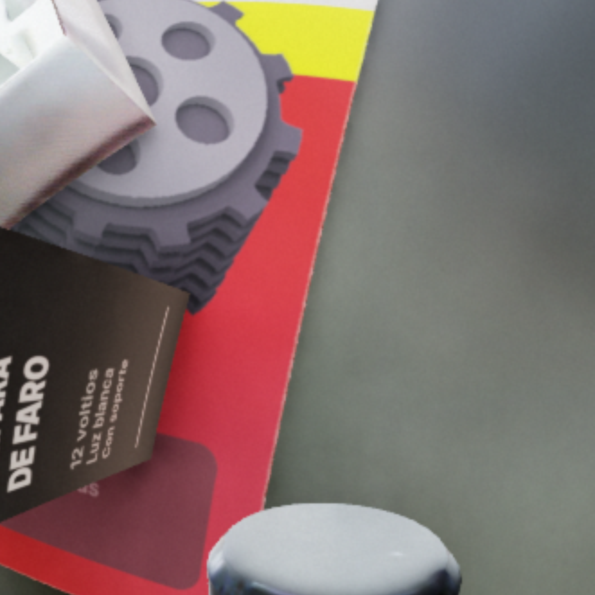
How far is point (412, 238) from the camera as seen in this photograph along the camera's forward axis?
0.16 metres

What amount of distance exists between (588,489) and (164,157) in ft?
0.58

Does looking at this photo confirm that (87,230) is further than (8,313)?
Yes

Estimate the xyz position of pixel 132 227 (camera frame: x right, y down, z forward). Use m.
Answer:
(-0.055, -0.025, 0.169)

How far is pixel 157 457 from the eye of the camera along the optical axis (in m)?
0.16

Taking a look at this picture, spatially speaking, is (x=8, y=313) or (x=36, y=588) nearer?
(x=8, y=313)

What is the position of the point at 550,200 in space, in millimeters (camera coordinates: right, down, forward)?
(79, -35, 151)

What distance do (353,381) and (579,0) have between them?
0.560 ft

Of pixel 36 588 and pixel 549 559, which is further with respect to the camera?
pixel 36 588

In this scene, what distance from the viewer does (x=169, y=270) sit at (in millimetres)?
164

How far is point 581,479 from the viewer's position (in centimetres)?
13.8

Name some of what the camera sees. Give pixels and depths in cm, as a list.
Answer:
- open box (38, 115): 13.6 cm

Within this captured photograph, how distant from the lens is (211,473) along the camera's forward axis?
0.503 ft

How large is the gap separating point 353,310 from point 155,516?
0.304ft

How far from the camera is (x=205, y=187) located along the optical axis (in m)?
0.17

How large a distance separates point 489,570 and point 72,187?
7.62 inches

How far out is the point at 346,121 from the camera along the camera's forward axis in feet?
0.53

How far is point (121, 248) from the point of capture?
6.63 inches
